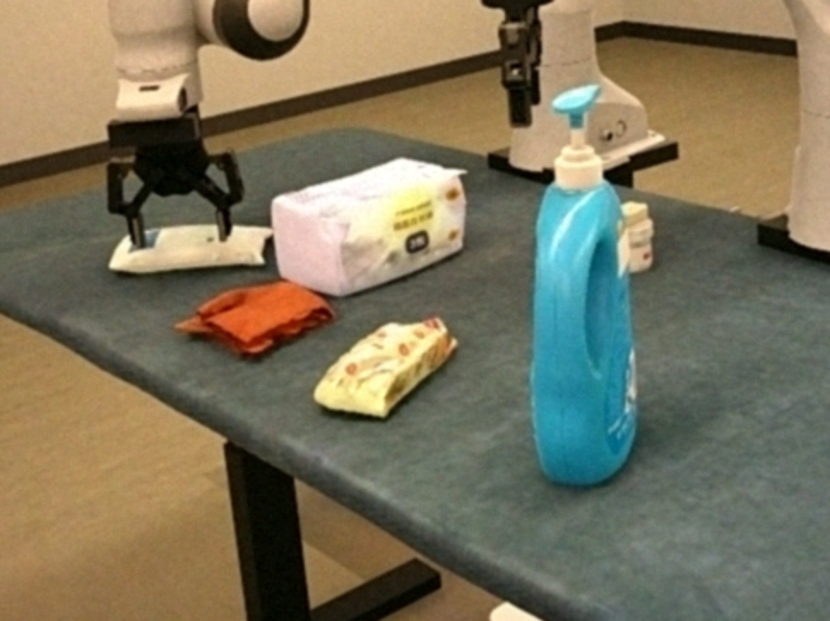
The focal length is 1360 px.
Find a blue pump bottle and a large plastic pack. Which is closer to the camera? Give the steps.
Blue pump bottle: pixel (567, 414), depth ≈ 99.8 cm
Large plastic pack: pixel (372, 247), depth ≈ 144.5 cm
Comparison: 99.8 < 144.5
Closer: blue pump bottle
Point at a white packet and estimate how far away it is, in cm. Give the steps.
Location: (182, 255)
Edges: (114, 252), (263, 242)
Size in pixels = √((263 − 114)² + (252 − 242)²) = 149 px
Real size ≈ 17.1 cm
Depth = focal length × real size / size in pixels = 1360 × 17.1 / 149 = 156.1 cm
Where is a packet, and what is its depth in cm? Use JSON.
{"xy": [392, 348], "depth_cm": 121.6}
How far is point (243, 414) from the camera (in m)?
1.183
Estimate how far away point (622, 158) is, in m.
1.815
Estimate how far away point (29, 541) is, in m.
2.453
